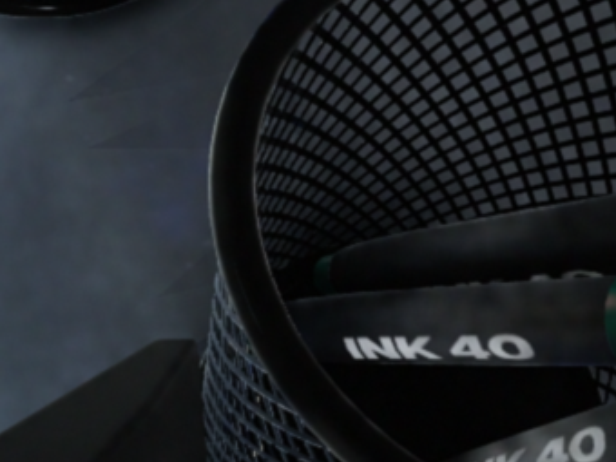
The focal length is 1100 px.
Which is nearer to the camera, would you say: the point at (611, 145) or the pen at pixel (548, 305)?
the pen at pixel (548, 305)
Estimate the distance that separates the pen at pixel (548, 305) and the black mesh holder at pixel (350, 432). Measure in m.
about 0.050 metres
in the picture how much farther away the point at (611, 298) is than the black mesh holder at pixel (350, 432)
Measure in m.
about 0.030 metres
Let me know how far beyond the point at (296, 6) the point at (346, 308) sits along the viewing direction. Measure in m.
about 0.051 metres
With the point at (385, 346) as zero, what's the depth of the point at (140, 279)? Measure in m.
about 0.046 metres
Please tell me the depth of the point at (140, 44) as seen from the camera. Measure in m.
about 0.247 metres
